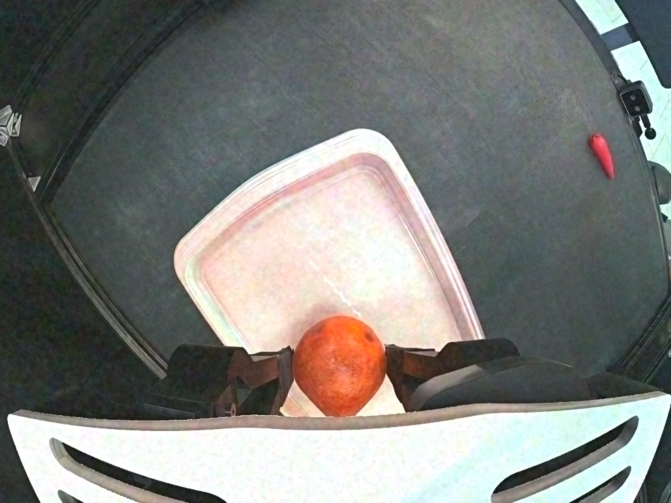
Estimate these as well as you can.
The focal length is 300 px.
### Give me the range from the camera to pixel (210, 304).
About 175 mm

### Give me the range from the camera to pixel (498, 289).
About 305 mm

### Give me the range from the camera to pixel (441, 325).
About 187 mm

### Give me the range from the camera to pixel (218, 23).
About 235 mm

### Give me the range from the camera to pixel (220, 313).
About 179 mm

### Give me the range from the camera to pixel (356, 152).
About 152 mm

